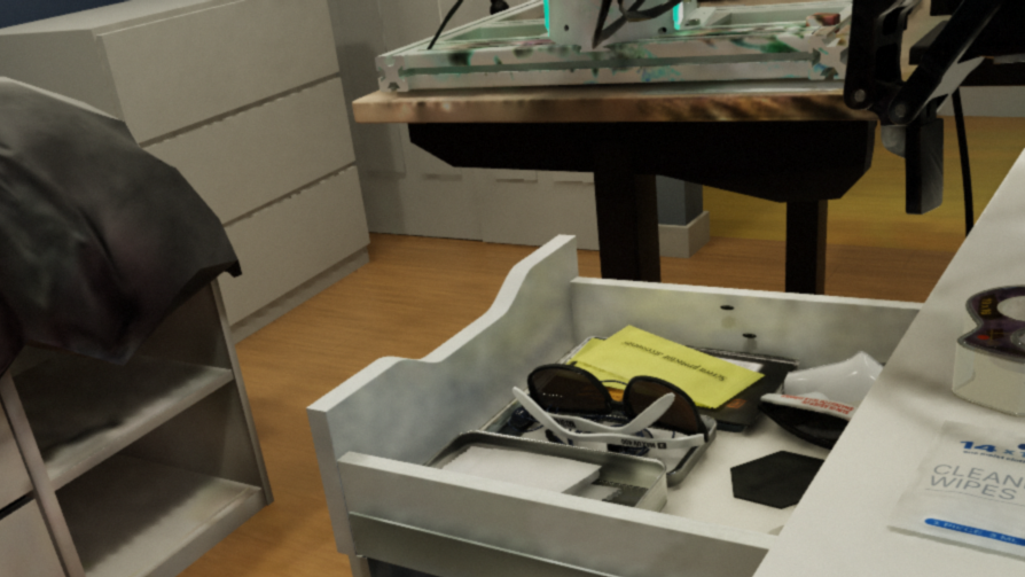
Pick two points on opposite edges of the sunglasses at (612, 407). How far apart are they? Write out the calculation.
True size: about 12.5 cm
Edge pixels: (514, 394), (701, 420)
Apparent size = sqrt((701 - 514)^2 + (420 - 394)^2) = 189 px
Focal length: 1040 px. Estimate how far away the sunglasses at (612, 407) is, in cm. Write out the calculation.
Depth = focal length * true size / apparent size = 1040 * 12.5 / 189 = 68.8 cm
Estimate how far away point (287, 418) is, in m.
2.21
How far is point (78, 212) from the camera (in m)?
1.45
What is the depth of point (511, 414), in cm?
75.3
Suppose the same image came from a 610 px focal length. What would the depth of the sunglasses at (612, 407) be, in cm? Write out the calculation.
Depth = focal length * true size / apparent size = 610 * 12.5 / 189 = 40.3 cm
